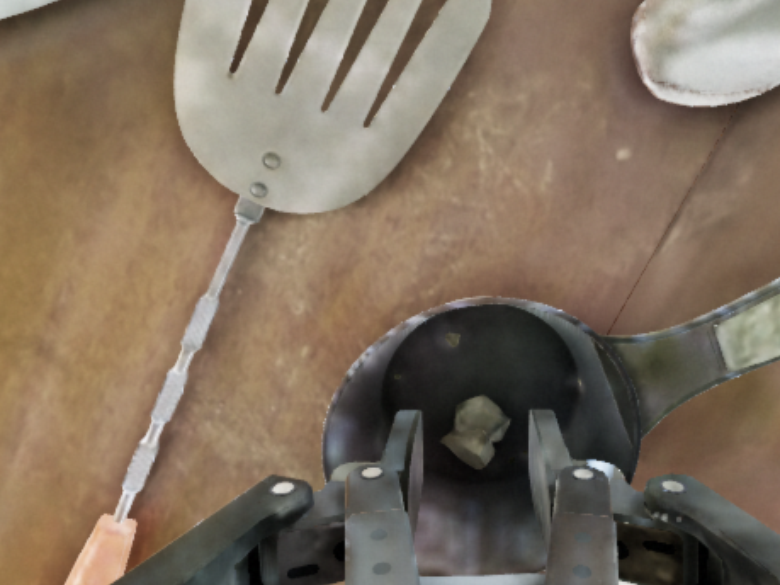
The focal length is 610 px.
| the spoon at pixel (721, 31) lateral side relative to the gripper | Right. |
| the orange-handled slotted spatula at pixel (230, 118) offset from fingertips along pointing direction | 0.9 cm. |
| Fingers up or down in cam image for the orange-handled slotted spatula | Up. |
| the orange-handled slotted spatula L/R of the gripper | Left. |
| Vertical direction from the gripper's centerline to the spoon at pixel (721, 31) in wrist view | Up. |
